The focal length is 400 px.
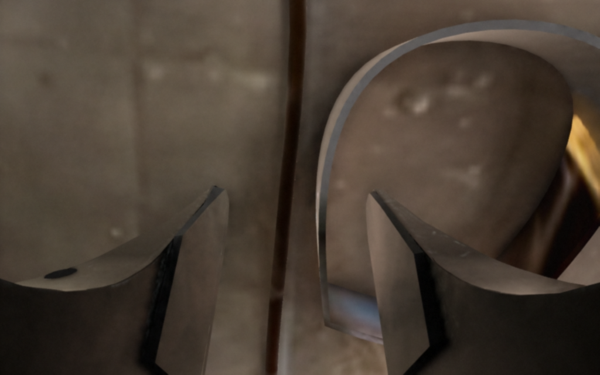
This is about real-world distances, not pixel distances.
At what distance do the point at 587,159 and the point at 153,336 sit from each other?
157 millimetres

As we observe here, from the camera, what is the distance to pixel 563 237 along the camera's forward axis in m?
0.150

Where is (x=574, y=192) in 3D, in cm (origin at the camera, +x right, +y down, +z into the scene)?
(10.4, 0.2, 15.2)

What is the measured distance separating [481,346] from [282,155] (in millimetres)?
109

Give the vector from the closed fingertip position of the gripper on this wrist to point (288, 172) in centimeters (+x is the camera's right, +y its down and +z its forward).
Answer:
(-0.3, -0.5, 1.7)

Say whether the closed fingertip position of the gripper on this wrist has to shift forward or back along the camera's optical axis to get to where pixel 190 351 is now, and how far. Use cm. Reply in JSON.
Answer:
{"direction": "back", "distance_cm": 3.8}

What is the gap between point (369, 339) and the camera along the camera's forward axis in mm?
155

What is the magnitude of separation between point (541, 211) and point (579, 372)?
0.474ft

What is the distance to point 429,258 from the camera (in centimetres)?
8.6

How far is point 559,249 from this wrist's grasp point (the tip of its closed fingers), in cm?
10.1

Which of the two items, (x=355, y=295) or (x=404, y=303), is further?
(x=355, y=295)

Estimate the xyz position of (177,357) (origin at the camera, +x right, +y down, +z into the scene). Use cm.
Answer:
(-2.9, 4.0, 9.4)

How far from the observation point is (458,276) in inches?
2.88

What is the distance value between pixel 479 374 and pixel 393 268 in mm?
45

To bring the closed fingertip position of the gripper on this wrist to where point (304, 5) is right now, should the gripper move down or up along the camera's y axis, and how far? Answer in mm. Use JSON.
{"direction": "up", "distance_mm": 63}

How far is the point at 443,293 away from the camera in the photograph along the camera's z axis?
80 millimetres

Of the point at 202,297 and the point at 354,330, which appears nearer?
the point at 202,297

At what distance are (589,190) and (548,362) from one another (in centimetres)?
12.6

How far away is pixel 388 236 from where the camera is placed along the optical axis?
4.49 inches

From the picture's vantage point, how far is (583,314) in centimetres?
4.1

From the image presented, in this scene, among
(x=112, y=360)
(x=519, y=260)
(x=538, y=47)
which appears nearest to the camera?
(x=112, y=360)

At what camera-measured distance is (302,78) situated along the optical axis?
0.490 feet

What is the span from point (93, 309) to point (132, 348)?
0.019 m

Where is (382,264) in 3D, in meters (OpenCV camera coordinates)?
(0.026, 0.024, 0.125)

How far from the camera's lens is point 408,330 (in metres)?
0.097

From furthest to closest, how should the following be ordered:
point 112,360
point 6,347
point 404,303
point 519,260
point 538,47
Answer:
point 519,260 → point 538,47 → point 404,303 → point 112,360 → point 6,347

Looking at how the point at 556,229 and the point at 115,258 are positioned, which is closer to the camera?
the point at 115,258
